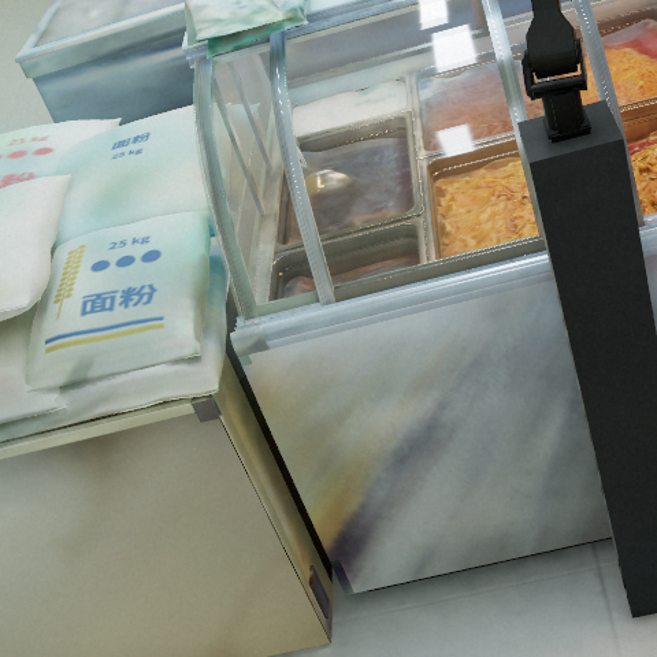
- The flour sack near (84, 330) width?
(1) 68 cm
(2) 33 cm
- 2
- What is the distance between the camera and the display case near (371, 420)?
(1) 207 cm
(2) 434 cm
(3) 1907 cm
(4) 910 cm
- 1
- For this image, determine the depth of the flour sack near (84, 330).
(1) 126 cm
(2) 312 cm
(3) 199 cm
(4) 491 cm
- 3
